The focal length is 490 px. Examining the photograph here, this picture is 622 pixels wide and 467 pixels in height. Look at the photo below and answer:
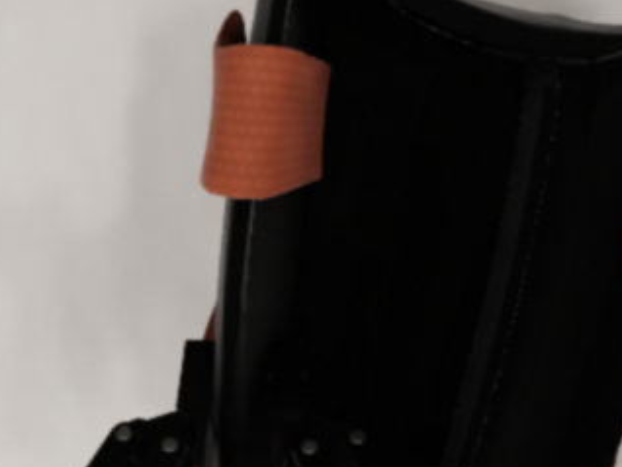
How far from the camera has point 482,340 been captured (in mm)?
89

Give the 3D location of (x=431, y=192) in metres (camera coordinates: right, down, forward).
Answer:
(0.025, -0.009, 0.101)

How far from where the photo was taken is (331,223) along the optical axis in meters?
0.126

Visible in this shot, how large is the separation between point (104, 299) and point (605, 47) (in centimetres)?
31.1

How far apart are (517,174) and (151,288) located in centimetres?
25.7

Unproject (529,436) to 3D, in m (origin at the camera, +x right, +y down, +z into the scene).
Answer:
(0.053, 0.048, 0.104)

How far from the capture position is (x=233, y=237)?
0.092m

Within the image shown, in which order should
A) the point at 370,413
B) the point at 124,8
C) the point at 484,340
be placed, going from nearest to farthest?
the point at 484,340, the point at 370,413, the point at 124,8

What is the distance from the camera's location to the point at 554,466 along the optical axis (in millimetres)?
107

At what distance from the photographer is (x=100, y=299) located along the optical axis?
0.308 metres

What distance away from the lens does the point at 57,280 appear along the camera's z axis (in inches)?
12.37

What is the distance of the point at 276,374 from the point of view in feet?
0.359

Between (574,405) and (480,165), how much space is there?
0.065 meters

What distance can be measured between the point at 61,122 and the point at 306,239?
0.767 feet

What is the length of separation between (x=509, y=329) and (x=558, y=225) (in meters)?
0.022

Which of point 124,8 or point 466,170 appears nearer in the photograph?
point 466,170

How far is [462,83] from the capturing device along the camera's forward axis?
0.296ft

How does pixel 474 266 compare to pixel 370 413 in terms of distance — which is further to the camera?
pixel 370 413

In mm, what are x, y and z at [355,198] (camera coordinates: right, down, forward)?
(11, -9, 121)

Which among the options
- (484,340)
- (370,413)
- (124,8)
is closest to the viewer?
(484,340)

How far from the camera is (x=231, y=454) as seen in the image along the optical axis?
0.107 metres

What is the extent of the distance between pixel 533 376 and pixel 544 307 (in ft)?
0.055
